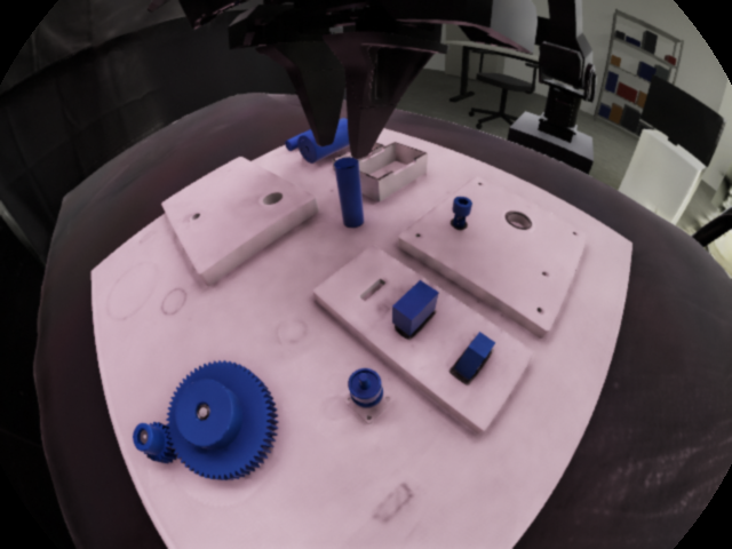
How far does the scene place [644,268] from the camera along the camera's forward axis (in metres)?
0.17

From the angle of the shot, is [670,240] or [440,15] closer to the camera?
[440,15]

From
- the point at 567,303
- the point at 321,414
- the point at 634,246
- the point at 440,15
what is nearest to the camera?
the point at 440,15

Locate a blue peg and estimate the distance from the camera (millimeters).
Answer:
(350, 168), 167 millimeters

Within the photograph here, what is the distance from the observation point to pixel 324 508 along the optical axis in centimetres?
9.2

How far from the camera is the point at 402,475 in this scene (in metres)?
0.10

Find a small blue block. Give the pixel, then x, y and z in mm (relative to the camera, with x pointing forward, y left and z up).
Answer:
(480, 351), at (110, -49, -33)

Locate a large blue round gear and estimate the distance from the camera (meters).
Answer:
(217, 451), 0.100 meters

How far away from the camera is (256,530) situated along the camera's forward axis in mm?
84

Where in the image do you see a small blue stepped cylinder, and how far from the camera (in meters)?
[363,384], 0.102 meters

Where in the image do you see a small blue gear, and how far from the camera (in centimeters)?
(156, 439), 9.4 centimeters

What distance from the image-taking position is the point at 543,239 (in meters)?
0.17

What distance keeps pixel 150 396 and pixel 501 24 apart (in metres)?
0.24

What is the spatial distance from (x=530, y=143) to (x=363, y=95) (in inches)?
14.33

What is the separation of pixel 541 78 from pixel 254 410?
20.57 inches

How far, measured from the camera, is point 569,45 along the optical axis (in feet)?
0.71

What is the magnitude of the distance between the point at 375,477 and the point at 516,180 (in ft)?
0.88

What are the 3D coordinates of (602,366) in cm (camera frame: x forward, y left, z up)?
(11.9, -13.7, -5.3)

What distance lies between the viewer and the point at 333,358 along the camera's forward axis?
14.1 centimetres

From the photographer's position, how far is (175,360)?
0.464ft

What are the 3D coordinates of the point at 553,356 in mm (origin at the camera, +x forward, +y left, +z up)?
(129, -103, -45)

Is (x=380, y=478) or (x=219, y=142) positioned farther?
(x=219, y=142)

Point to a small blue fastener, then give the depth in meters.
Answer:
(461,207), 0.170 meters
